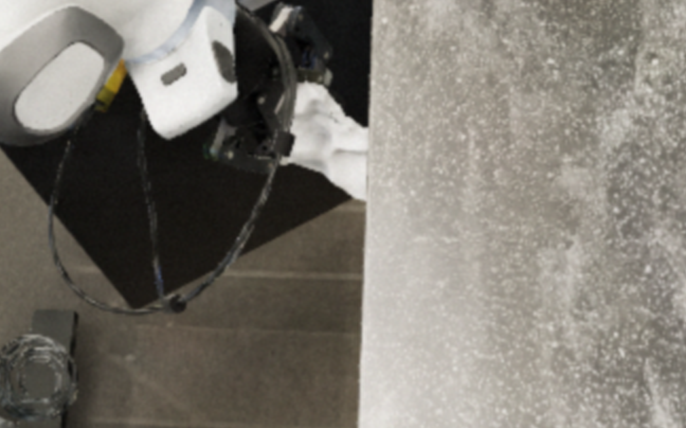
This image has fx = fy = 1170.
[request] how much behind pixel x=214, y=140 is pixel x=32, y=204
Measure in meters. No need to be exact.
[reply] 0.9
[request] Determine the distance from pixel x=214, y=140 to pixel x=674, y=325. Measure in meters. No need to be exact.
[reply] 0.4
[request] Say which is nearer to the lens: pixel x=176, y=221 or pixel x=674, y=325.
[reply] pixel x=674, y=325
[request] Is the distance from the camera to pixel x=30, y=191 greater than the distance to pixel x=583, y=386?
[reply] Yes
